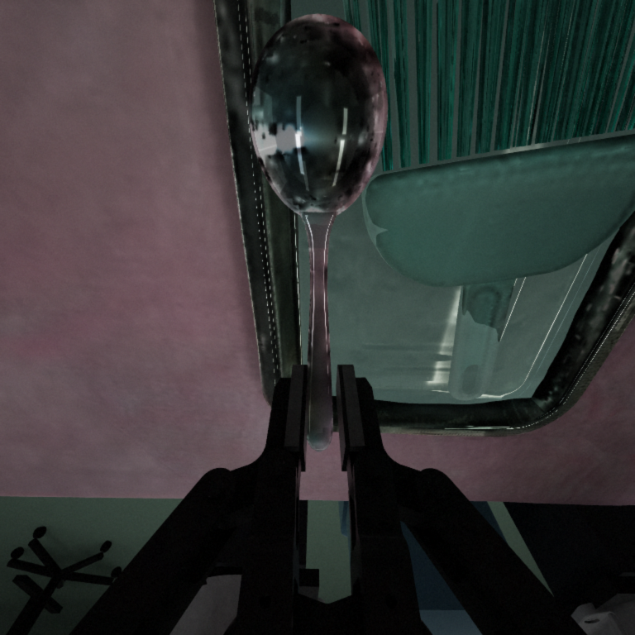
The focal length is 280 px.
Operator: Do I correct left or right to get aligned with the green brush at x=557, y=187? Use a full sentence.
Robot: In the photo, the green brush at x=557, y=187 is found to the right of the gripper.
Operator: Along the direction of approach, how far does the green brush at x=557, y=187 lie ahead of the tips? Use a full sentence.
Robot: Ignoring sideways offset, the green brush at x=557, y=187 is ahead of the fingertips along the tool axis by 5.0 cm.
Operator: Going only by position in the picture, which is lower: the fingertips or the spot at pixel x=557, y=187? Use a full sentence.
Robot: The fingertips are lower in the picture.
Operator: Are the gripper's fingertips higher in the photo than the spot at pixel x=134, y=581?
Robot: Yes.
